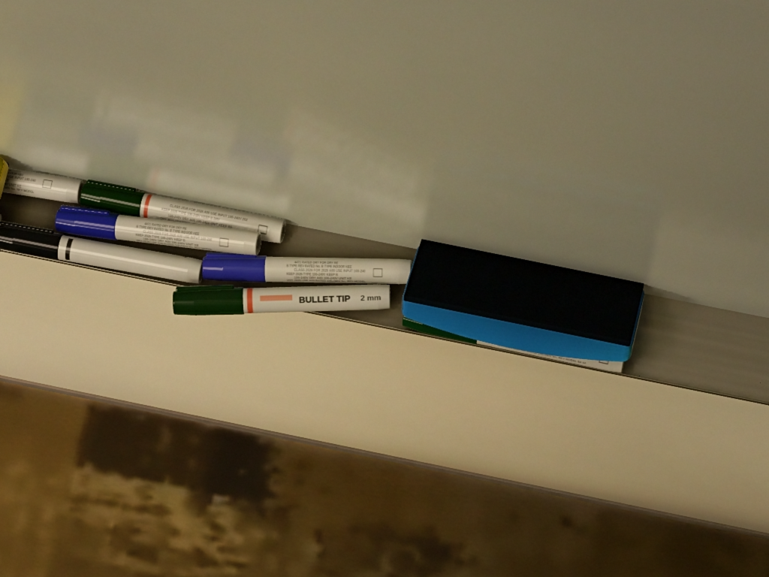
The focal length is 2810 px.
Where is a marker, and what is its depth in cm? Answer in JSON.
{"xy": [331, 298], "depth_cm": 182.4}
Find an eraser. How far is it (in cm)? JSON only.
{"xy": [607, 333], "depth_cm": 177.3}
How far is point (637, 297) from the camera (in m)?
1.796
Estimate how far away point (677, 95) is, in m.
1.440
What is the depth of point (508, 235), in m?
1.767
